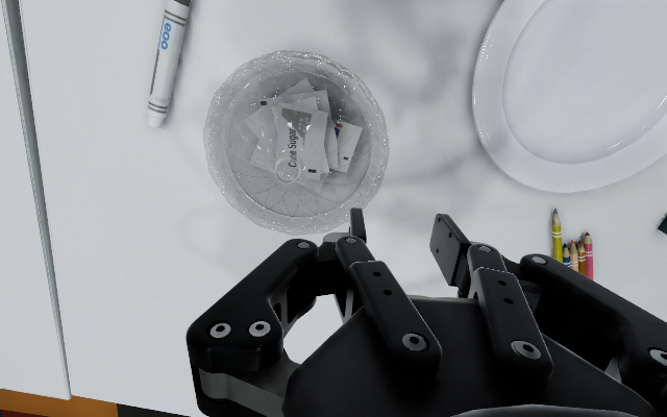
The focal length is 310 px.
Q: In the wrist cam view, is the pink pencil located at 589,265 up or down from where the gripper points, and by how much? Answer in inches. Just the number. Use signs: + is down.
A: +3.6
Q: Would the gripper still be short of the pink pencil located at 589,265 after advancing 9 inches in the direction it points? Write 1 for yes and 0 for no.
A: 0
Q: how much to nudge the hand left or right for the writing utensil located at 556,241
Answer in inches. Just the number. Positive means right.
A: +6.8
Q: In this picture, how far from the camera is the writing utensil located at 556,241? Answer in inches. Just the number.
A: 11.5
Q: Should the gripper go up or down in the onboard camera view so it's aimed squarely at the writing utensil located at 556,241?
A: down
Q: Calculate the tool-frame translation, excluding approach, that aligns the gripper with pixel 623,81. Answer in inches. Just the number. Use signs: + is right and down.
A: (+7.5, -2.9)
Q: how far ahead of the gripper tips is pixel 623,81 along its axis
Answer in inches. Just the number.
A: 4.5
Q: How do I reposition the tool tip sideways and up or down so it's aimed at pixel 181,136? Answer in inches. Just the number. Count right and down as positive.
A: (-6.7, -1.2)
